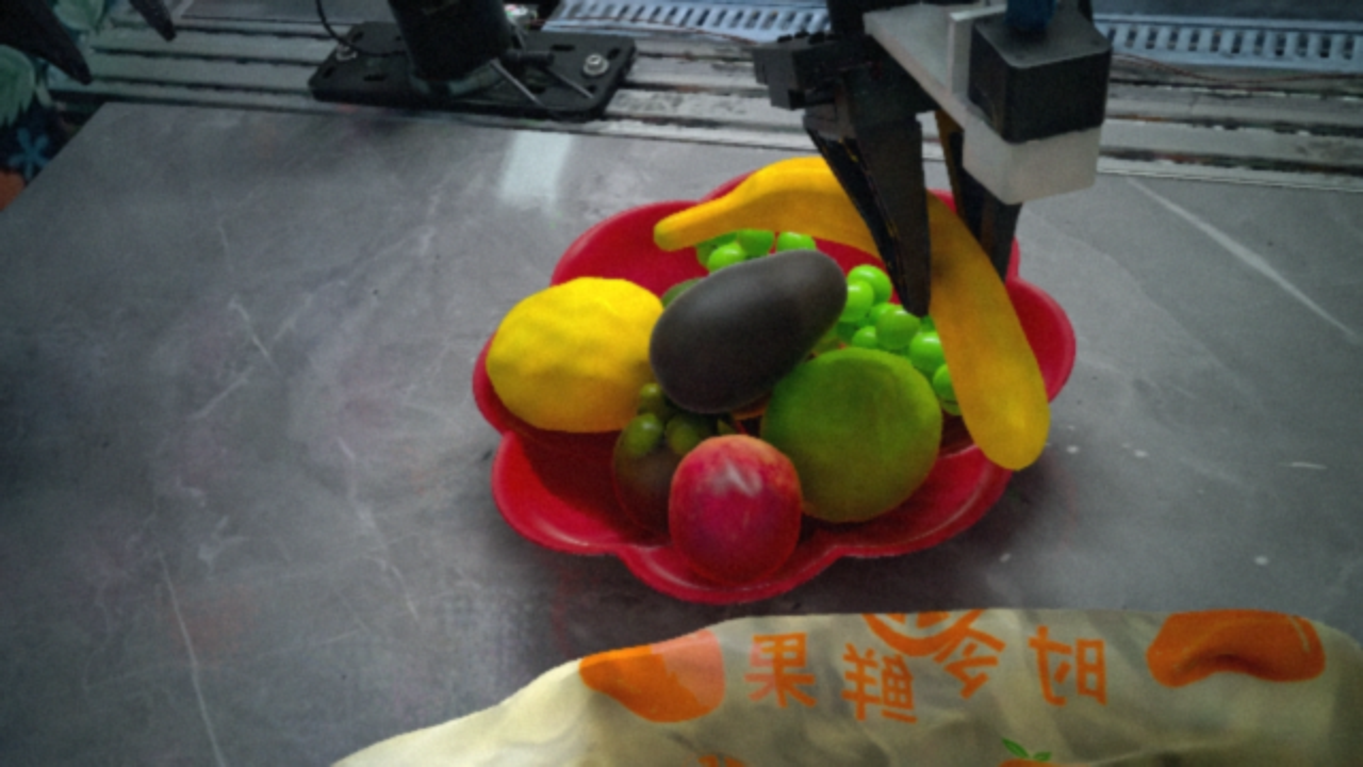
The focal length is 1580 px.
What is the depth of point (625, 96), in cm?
91.1
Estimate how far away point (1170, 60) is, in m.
0.83
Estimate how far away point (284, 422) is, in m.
0.78
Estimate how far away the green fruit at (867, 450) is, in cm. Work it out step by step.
Real span ≈ 6.8 cm
Edges: (815, 358), (898, 506)
Span in the image = √((898 - 815)² + (506 - 358)²) = 170 px
Distance from the camera = focal length · real span / span in the image = 1580 · 6.8 / 170 = 63.2 cm
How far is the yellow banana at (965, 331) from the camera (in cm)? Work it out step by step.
Real span ≈ 2.7 cm
Edges: (939, 341), (1015, 315)
Span in the image = √((1015 - 939)² + (341 - 315)²) = 80 px
Distance from the camera = focal length · real span / span in the image = 1580 · 2.7 / 80 = 53.3 cm
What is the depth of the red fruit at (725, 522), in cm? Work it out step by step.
Real span ≈ 5.6 cm
Edges: (694, 569), (774, 448)
Span in the image = √((774 - 694)² + (569 - 448)²) = 145 px
Distance from the camera = focal length · real span / span in the image = 1580 · 5.6 / 145 = 61.0 cm
